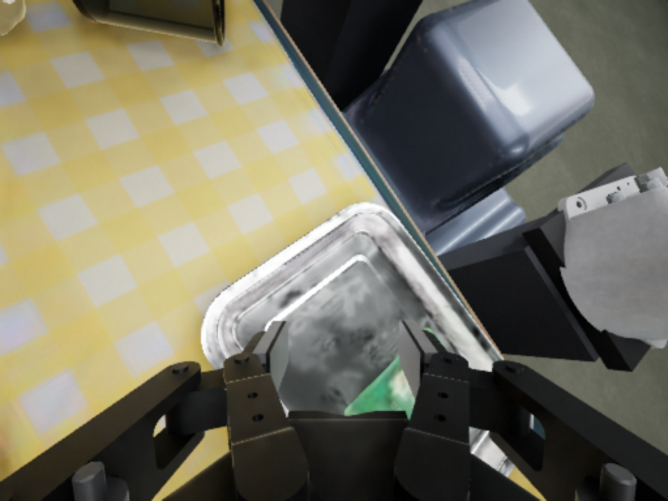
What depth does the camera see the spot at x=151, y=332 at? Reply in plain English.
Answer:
Measured from the camera, the spot at x=151, y=332 is 0.211 meters away.
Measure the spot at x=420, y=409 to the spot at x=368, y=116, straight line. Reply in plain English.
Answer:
A string stretched from the spot at x=420, y=409 to the spot at x=368, y=116 would measure 0.478 meters.
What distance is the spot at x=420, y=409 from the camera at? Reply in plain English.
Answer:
Relative to the camera, the spot at x=420, y=409 sits at a depth of 0.071 meters.
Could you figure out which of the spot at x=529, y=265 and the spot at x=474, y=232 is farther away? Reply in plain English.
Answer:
Of the spot at x=529, y=265 and the spot at x=474, y=232, the camera is farther from the spot at x=474, y=232.
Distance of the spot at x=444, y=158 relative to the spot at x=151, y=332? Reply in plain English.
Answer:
The estimated distance from the spot at x=444, y=158 to the spot at x=151, y=332 is 0.379 meters.
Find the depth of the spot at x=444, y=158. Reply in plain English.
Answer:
The range from the camera to the spot at x=444, y=158 is 0.405 meters.
